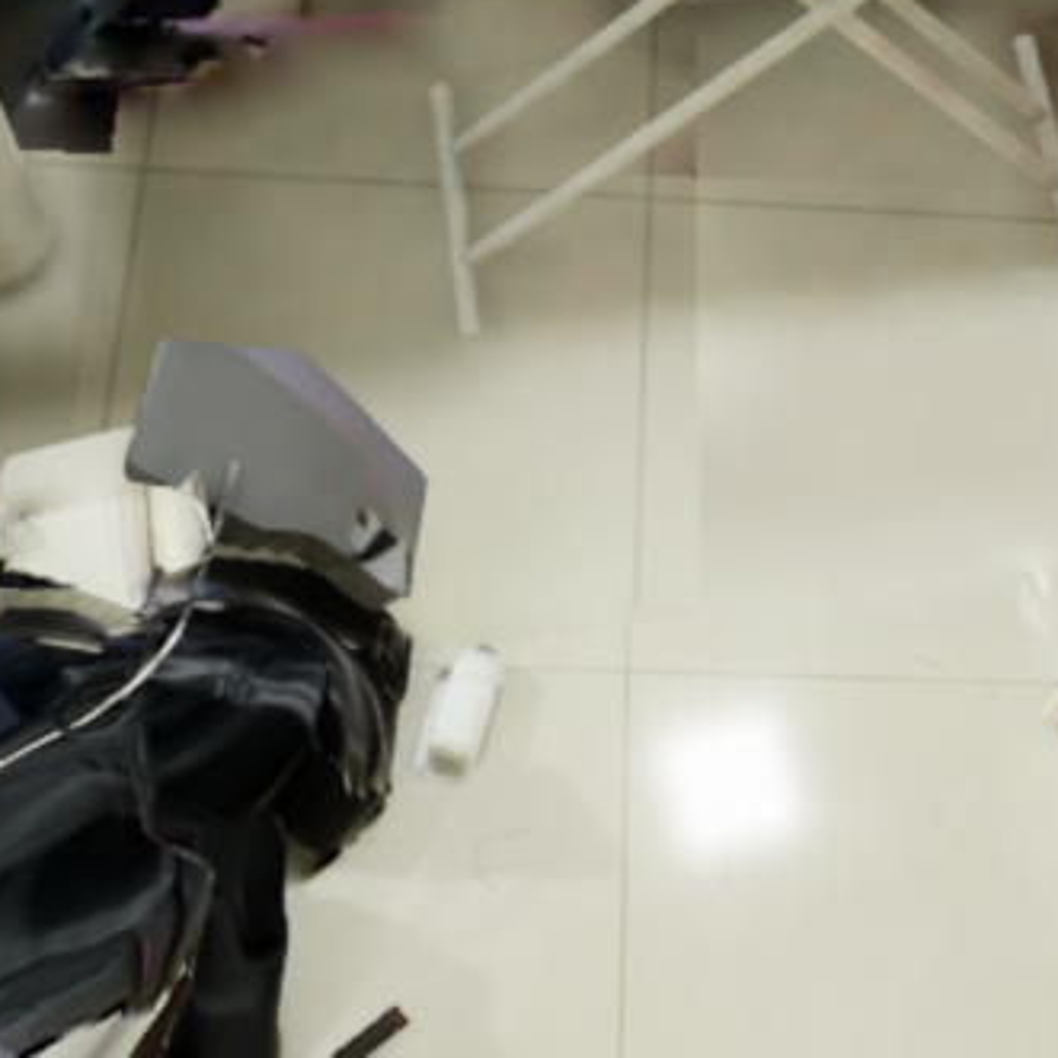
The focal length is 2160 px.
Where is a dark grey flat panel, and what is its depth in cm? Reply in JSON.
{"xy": [273, 397], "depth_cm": 213.7}
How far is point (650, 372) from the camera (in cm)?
250.8
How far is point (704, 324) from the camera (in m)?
2.54
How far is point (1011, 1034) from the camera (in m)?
2.22
